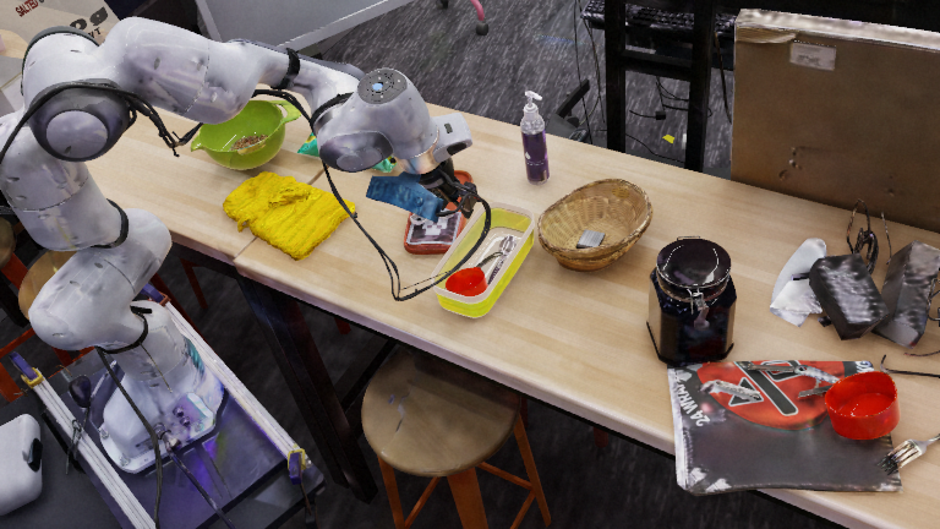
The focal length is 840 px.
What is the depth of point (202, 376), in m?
1.48
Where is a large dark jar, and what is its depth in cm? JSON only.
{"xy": [678, 279], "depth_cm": 124.7}
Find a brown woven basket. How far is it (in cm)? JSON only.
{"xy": [572, 212], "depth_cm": 157.4}
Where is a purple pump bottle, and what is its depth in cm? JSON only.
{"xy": [539, 167], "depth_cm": 167.3}
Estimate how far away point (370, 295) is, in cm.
156.3
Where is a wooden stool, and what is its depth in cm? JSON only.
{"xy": [404, 423], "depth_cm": 173.7}
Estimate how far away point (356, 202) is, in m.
1.76
